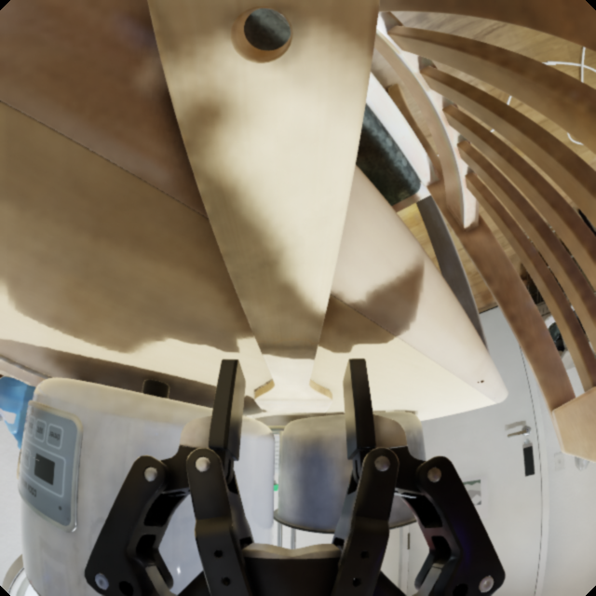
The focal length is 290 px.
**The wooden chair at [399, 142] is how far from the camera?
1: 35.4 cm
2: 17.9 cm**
1

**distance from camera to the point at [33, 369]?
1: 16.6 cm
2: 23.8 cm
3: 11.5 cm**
2

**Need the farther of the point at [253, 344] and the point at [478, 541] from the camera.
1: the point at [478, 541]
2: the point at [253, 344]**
2

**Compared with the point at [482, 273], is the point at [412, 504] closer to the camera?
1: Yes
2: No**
1

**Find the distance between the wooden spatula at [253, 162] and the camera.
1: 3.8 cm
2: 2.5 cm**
1

